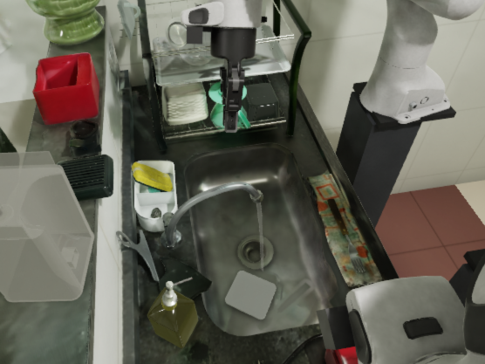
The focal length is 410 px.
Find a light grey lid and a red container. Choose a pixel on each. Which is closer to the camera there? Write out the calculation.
Light grey lid: at (243, 286), depth ≈ 104.2 cm
Red container: at (58, 83), depth ≈ 90.2 cm
Comparison: 90.2 < 104.2
Closer to the camera: red container
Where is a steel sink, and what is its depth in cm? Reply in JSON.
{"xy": [262, 161], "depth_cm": 125.3}
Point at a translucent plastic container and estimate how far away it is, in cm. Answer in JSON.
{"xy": [23, 251], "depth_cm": 48.2}
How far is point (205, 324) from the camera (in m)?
0.845
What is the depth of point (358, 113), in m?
1.124
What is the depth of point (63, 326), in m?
0.556
